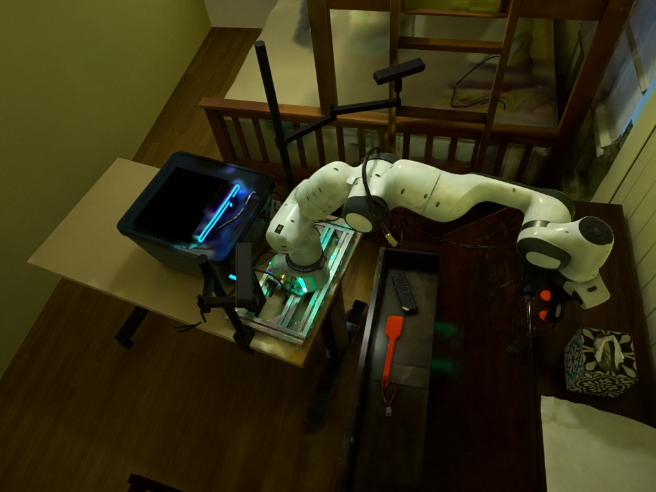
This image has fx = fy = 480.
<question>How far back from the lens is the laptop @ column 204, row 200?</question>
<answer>1.65 meters</answer>
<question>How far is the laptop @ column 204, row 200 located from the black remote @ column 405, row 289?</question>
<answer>0.79 meters</answer>
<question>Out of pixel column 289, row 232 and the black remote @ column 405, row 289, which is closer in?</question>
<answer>pixel column 289, row 232</answer>
